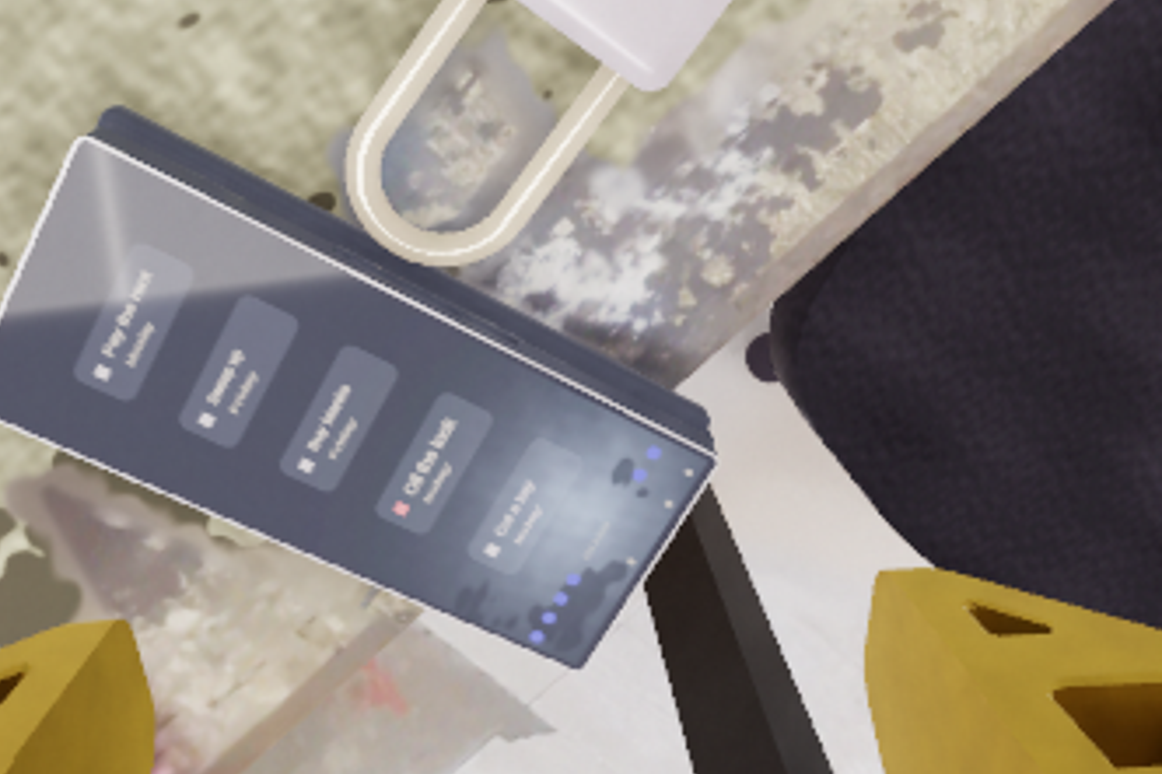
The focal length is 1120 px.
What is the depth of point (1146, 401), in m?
0.79
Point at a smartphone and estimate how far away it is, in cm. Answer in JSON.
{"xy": [502, 534], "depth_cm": 28.3}
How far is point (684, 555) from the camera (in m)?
0.59
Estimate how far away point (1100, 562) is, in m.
0.83
